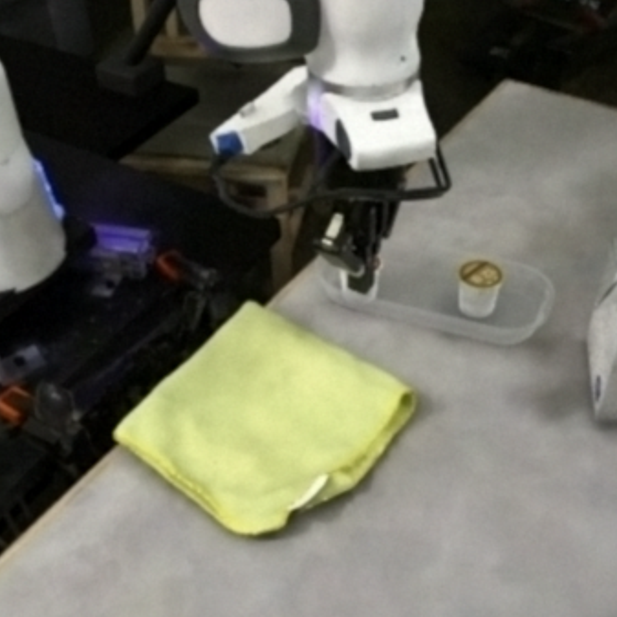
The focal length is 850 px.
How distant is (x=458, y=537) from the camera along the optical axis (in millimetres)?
710

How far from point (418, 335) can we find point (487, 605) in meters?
0.30

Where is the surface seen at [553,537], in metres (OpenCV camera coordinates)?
(0.204, 0.190, 0.708)

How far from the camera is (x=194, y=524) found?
72.7 centimetres

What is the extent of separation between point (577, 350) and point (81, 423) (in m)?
0.50

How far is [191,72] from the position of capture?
6.477 feet

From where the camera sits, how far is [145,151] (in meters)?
1.73

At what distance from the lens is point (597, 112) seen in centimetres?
121.8

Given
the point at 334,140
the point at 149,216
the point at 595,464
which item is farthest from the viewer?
the point at 149,216

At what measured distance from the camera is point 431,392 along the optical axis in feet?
2.73

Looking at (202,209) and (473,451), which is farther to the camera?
(202,209)

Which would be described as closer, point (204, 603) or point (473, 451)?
point (204, 603)

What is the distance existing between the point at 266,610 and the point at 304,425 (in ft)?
0.60

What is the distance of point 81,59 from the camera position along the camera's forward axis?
4.735ft

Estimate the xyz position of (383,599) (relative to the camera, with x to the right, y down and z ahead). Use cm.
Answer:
(5.9, 23.0, 67.0)

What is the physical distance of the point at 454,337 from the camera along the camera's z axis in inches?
34.93

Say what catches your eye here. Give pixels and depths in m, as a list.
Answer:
- yellow towel (237, 432): 0.788 m

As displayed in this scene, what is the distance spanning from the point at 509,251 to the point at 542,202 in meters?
0.11
